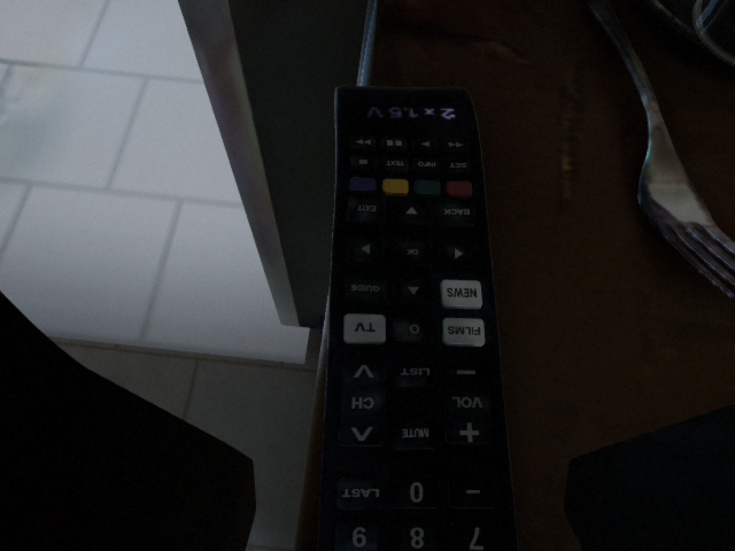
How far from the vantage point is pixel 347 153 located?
0.516ft

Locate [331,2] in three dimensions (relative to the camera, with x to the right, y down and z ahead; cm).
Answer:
(-2.6, -19.8, 39.8)

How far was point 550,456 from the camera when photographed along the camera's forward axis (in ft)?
0.489

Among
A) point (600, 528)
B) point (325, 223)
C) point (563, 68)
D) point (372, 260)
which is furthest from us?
point (325, 223)

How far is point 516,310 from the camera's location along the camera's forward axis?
0.548ft

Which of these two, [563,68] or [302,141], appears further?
[302,141]

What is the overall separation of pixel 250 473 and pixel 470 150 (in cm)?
10.6

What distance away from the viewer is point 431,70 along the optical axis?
20.8 centimetres

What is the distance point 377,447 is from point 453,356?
0.093 ft

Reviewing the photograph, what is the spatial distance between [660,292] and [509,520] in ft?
0.309

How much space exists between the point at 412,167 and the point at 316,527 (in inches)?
3.93

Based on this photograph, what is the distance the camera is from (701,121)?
0.663ft

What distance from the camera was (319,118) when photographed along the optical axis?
51.5 centimetres

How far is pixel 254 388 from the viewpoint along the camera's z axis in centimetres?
103.1

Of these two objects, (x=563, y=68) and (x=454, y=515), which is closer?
(x=454, y=515)

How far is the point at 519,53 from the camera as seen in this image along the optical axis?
214 mm

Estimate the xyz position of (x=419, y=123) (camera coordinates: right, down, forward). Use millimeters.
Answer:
(15, -45, 162)
